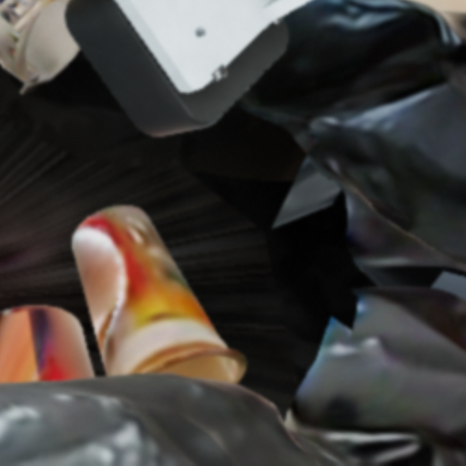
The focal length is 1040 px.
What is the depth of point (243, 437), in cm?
22.6
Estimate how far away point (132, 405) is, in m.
0.21
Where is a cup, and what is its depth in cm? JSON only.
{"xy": [121, 261], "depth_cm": 41.3}
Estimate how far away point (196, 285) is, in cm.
46.0
